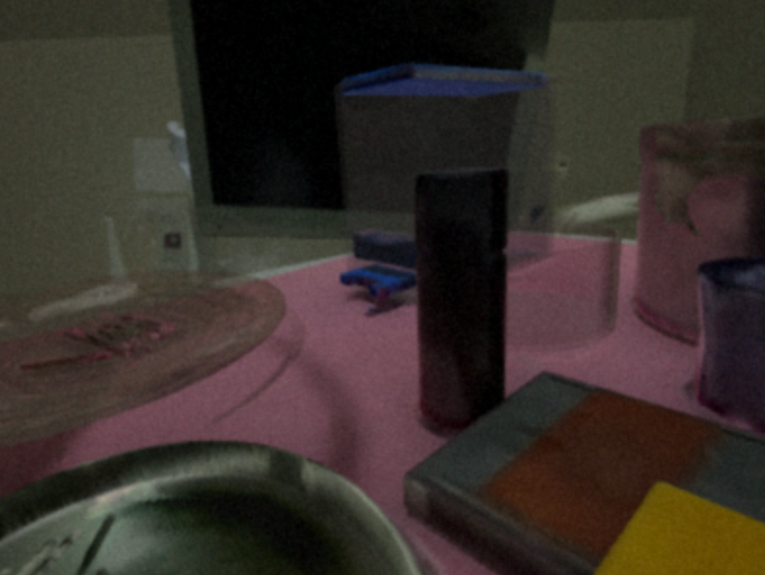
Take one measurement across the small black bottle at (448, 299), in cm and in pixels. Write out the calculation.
Actual size ≈ 1.7 cm
Endpoints: (417, 299), (506, 299)
Apparent size = 506 - 417 = 89 px
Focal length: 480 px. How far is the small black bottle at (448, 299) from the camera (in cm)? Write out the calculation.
Distance = focal length * actual size / apparent size = 480 * 1.7 / 89 = 9.2 cm
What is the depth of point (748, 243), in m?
0.116
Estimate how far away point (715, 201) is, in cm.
12.0
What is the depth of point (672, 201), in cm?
13.1
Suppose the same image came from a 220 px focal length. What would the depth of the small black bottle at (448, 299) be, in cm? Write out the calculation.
Distance = focal length * actual size / apparent size = 220 * 1.7 / 89 = 4.2 cm
